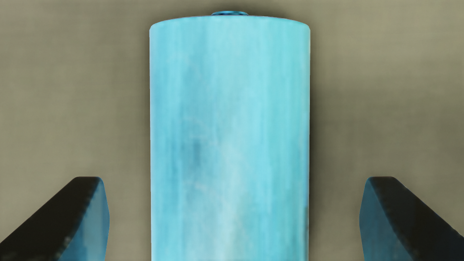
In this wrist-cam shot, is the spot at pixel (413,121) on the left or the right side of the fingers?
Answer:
right
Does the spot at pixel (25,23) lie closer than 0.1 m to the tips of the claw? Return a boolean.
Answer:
true
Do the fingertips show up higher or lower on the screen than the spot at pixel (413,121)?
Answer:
lower
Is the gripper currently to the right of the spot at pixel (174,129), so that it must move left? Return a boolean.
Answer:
true
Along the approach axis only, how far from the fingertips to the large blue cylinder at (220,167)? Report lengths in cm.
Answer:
0.8
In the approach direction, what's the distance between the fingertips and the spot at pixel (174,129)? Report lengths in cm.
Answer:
1.5
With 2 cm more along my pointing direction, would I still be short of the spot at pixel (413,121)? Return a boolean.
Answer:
true
